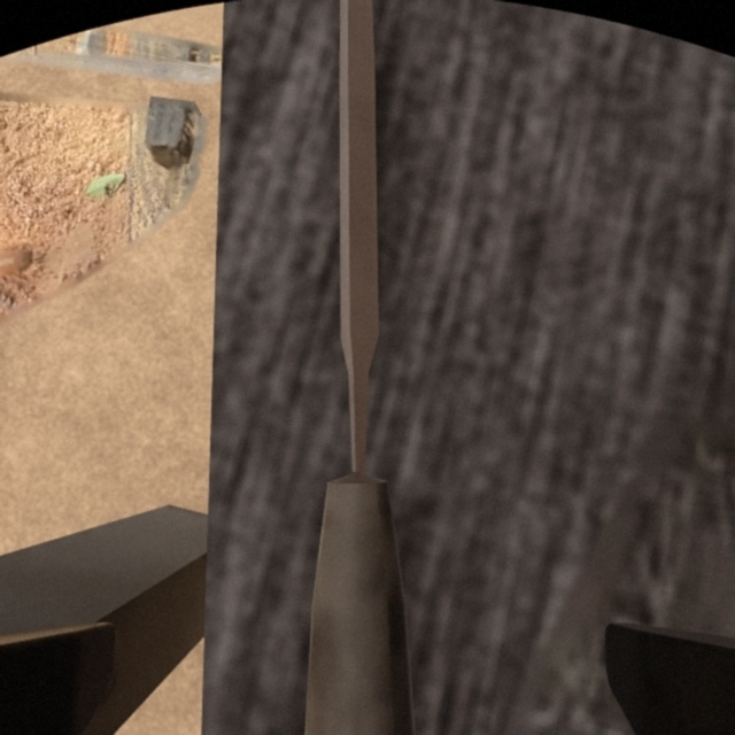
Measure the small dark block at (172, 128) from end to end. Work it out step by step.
True size ≈ 10.9 cm
Edges: (169, 162), (176, 98)
Size in the image = √((176 − 169)² + (162 − 98)²) = 64 px
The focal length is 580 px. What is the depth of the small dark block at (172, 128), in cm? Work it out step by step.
Depth = focal length × true size ÷ size in the image = 580 × 10.9 ÷ 64 = 98.8 cm
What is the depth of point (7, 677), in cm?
7.5
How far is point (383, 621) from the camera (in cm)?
10.4
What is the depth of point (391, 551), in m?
0.11
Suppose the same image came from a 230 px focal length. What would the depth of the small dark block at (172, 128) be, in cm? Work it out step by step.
Depth = focal length × true size ÷ size in the image = 230 × 10.9 ÷ 64 = 39.2 cm
